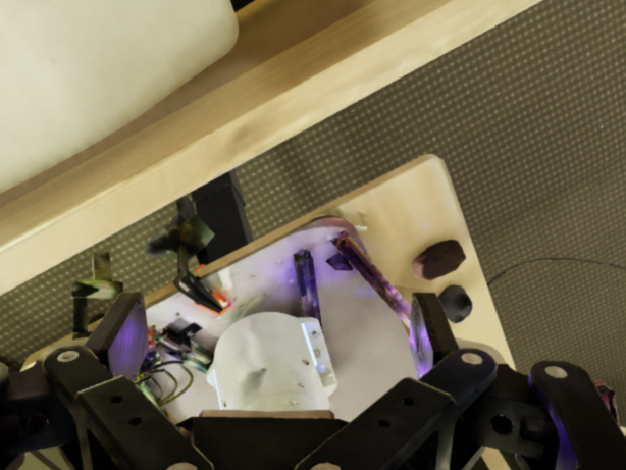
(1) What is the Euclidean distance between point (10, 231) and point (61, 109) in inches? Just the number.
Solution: 2.1
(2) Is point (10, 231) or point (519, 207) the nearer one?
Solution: point (10, 231)
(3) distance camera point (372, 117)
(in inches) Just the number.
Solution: 62.5
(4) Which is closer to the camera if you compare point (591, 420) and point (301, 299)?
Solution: point (591, 420)
